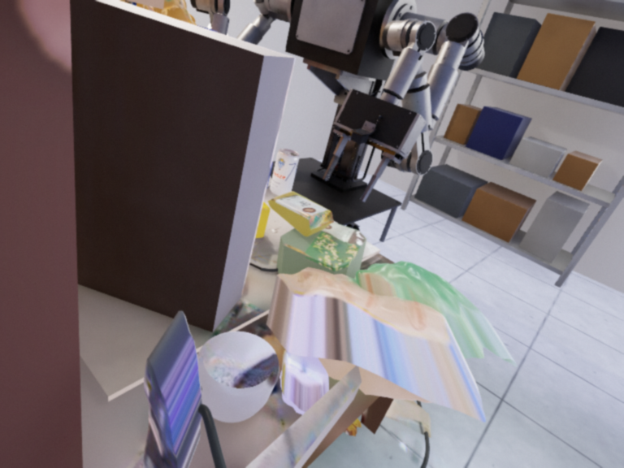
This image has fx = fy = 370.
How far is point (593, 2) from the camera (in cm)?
175.5
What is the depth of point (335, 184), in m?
1.44
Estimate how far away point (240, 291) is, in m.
0.57
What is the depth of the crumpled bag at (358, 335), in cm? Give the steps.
Actual size: about 28.4 cm
Opposite edges: (270, 303), (473, 378)
Size in pixels = sqrt((473 - 270)^2 + (378 - 303)^2) = 216 px
Distance from the camera = focal length * actual size / size in pixels = 370 * 28.4 / 216 = 48.6 cm
